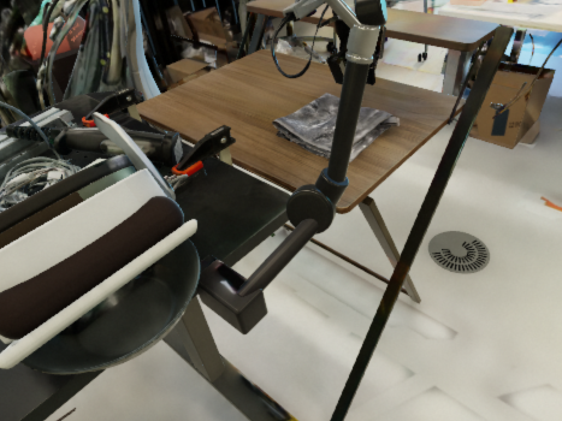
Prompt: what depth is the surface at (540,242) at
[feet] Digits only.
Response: 4.7

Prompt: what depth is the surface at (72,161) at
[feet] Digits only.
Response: 2.1

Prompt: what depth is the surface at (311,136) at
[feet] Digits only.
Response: 2.5

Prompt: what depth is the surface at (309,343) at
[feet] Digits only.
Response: 4.0

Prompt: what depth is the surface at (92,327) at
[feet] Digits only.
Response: 1.3

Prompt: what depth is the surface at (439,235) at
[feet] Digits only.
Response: 5.0

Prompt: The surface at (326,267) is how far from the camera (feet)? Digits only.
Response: 4.8

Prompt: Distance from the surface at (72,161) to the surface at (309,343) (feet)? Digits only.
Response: 2.8

